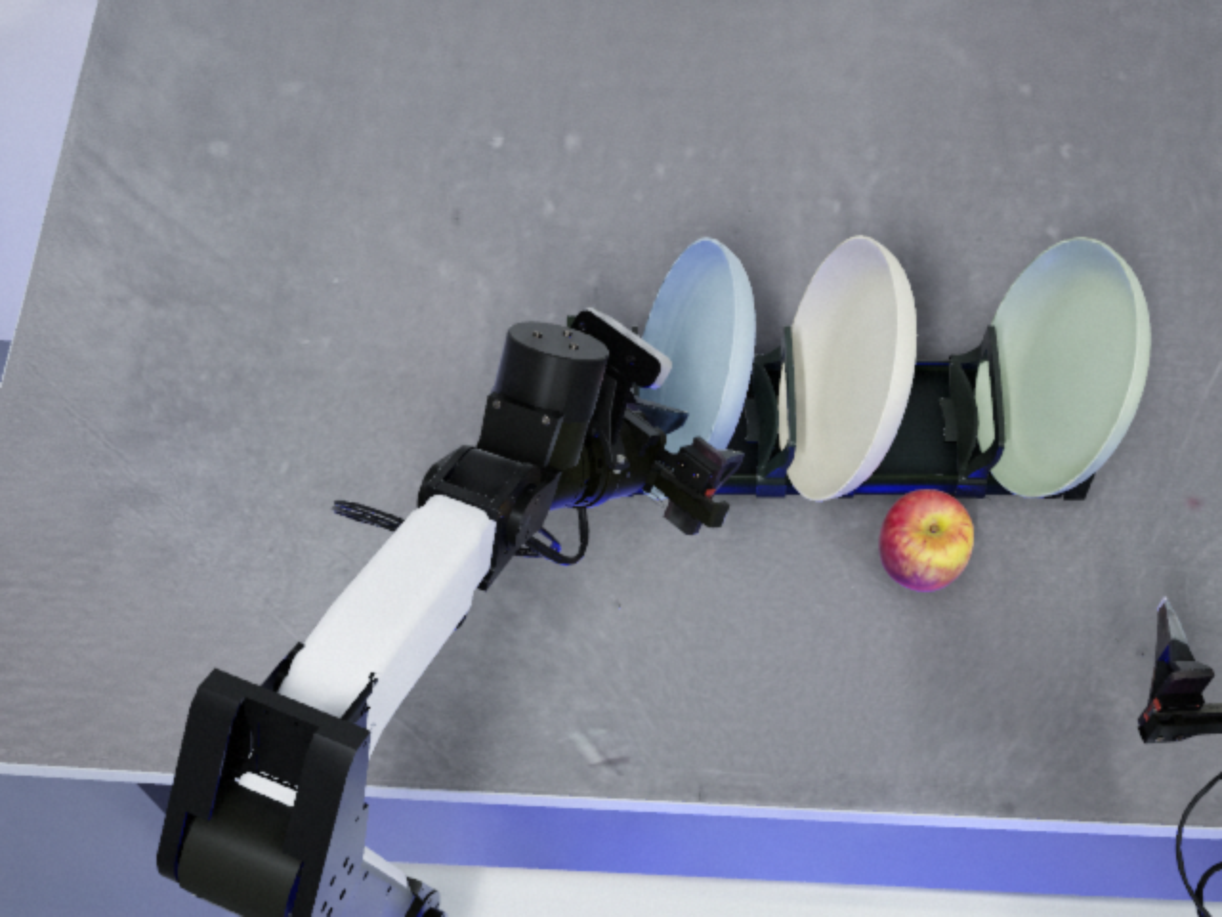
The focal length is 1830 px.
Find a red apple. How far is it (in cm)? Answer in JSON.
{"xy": [936, 526], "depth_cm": 132.5}
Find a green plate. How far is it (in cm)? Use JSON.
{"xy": [1083, 362], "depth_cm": 134.2}
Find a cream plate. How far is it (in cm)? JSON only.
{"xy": [873, 352], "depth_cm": 133.9}
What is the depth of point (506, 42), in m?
1.62
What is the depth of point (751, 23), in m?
1.61
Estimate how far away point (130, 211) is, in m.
1.55
